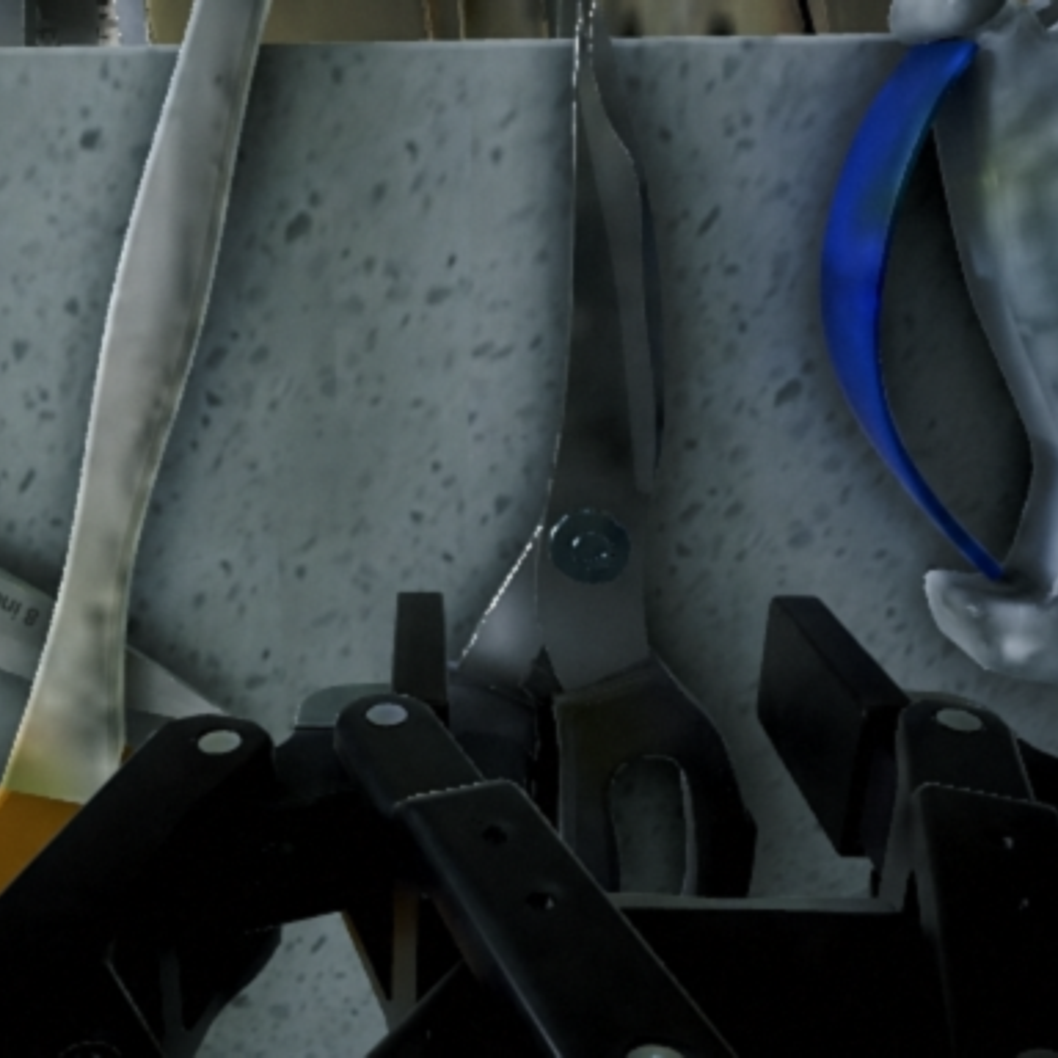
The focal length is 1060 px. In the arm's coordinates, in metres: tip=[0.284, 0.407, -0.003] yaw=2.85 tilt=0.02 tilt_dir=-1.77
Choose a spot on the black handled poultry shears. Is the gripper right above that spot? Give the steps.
Black handled poultry shears: at (566, 775)
Spot straight below the gripper: (560, 548)
Offset right in the image ≈ 0.004 m
Offset up in the image ≈ -0.051 m
Image right, in the arm's axes = (cos(yaw), sin(yaw)) = (cos(2.85), sin(2.85)) = (-0.958, 0.287)
Image up, in the arm's axes = (-sin(yaw), cos(yaw)) = (-0.287, -0.958)
Move = offset right × image right + offset up × image up = 0.004 × (-0.958, 0.287) + (-0.051) × (-0.287, -0.958) = (0.011, 0.050) m
New position = tip + move = (0.284, 0.407) + (0.011, 0.050) = (0.295, 0.457) m
Length of the move = √(0.011² + 0.050²) = 0.051 m
Lined up (within 0.02 m)? 0.051 ≥ 0.02, so no
